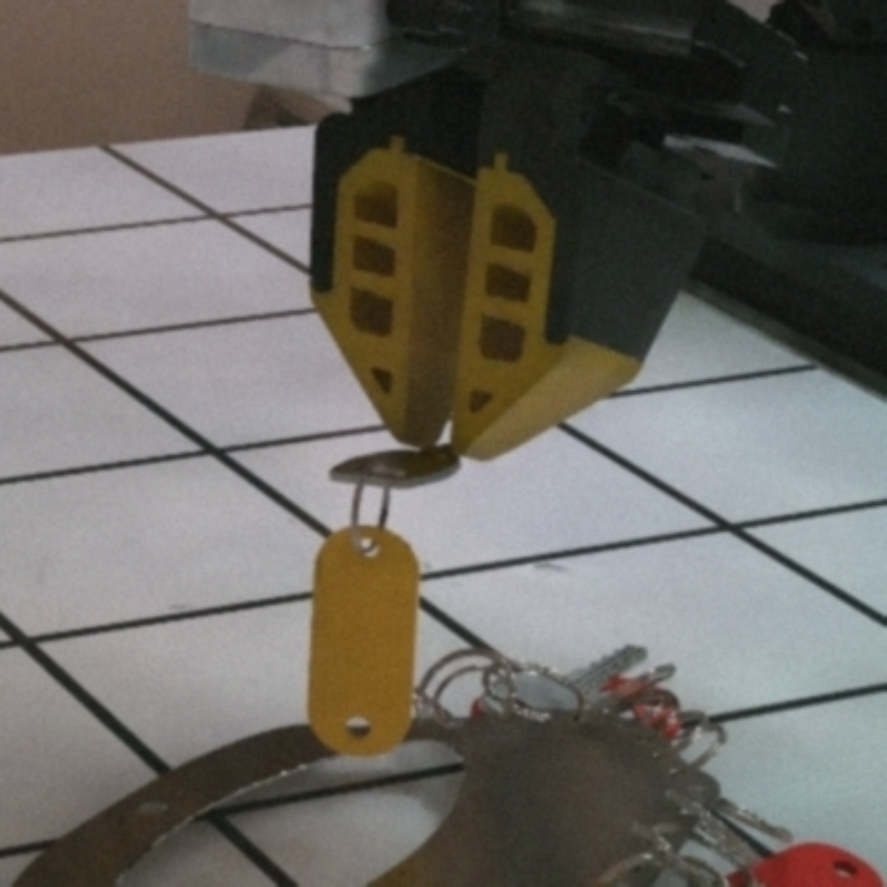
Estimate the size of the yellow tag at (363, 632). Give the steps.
Real span ≈ 5.0 cm
Opposite edges: (357, 756), (369, 525)
Apparent span = √((369 − 357)² + (756 − 525)²) = 231 px
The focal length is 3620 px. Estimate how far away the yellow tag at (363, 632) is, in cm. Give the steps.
Depth = focal length × real span ÷ apparent span = 3620 × 5.0 ÷ 231 = 78.4 cm
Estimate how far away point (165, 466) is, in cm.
97.1
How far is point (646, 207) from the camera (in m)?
0.740
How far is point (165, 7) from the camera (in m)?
1.361
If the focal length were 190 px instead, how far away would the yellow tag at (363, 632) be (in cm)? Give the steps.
Depth = focal length × real span ÷ apparent span = 190 × 5.0 ÷ 231 = 4.1 cm
